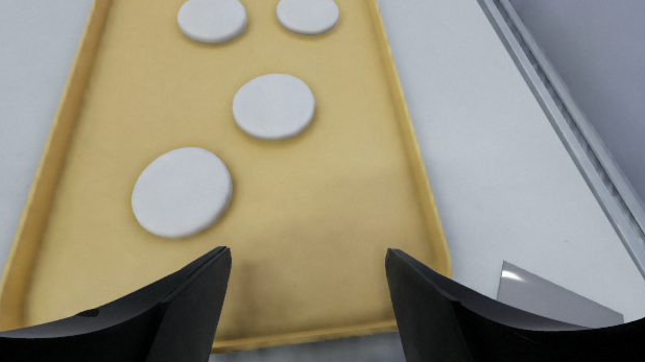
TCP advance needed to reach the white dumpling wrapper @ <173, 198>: 38 mm
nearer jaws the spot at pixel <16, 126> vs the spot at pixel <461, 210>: The spot at pixel <461, 210>
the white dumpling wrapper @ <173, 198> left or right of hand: Left
